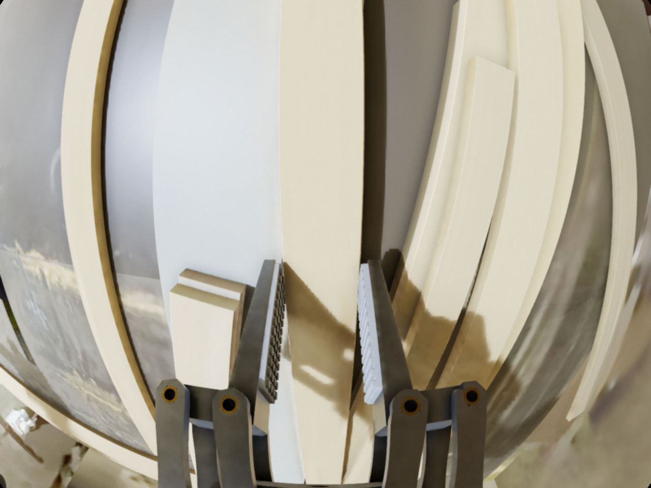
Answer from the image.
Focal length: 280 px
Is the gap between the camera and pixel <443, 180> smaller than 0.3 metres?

yes

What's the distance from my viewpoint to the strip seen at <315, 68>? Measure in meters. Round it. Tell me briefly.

From where the picture was taken, the strip seen at <315, 68> is about 0.09 metres away.

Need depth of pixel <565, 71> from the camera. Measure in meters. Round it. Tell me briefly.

The camera is separated from pixel <565, 71> by 0.09 metres.

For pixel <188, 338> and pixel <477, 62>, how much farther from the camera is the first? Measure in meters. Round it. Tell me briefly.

How much farther pixel <188, 338> is than pixel <477, 62> from the camera: 0.03 metres.

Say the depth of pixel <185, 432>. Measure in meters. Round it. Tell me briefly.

Pixel <185, 432> is at a depth of 0.06 metres.

